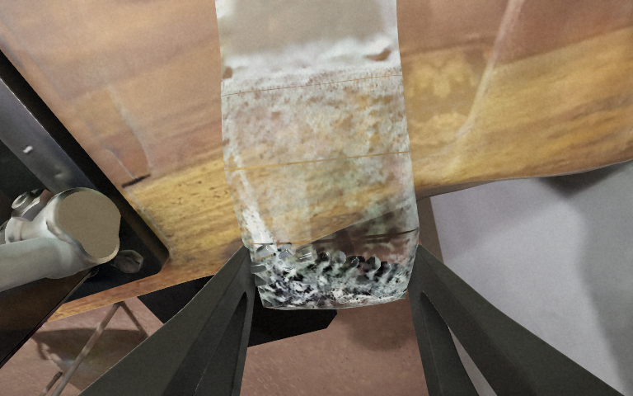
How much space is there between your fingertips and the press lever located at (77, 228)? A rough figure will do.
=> That's about 10 centimetres.
